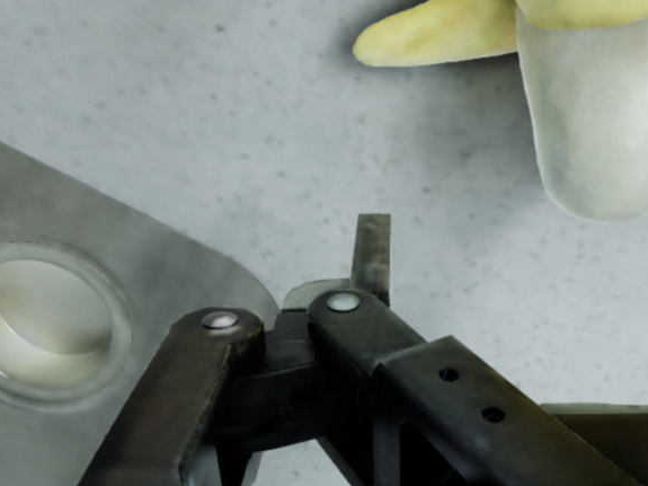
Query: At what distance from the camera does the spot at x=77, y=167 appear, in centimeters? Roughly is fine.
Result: Its depth is about 23 cm.
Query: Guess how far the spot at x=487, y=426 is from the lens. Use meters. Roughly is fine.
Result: Somewhere near 0.08 m.
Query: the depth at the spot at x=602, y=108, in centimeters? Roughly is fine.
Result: The camera is 15 cm from the spot at x=602, y=108.
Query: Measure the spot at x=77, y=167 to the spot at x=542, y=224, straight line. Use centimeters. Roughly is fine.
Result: About 15 cm apart.
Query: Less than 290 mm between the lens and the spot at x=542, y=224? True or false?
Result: true
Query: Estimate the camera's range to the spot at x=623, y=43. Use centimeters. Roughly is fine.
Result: Maybe 15 cm.
